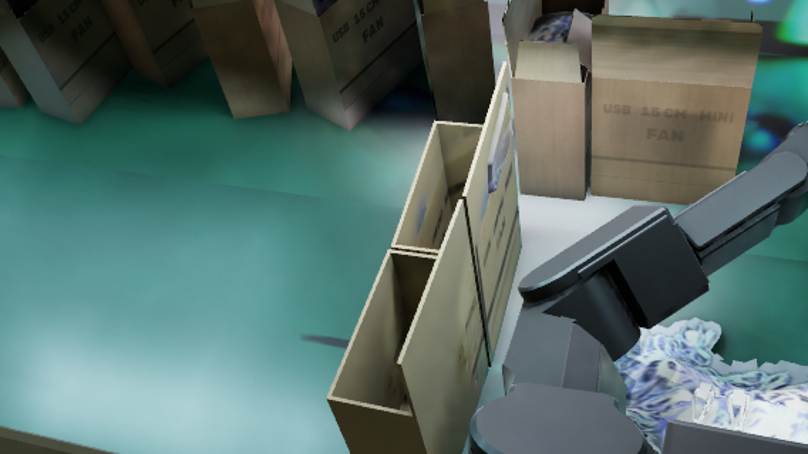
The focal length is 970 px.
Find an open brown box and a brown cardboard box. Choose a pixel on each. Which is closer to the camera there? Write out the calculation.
Open brown box: at (694, 100), depth ≈ 122.0 cm
Brown cardboard box: at (76, 30), depth ≈ 162.2 cm
Comparison: 122.0 < 162.2
Closer: open brown box
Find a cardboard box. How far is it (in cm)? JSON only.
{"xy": [399, 437], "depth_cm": 104.1}
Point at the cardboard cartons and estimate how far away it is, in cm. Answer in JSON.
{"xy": [487, 191], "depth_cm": 110.3}
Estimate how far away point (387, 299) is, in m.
1.135
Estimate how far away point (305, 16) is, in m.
1.419
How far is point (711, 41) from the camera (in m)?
1.130
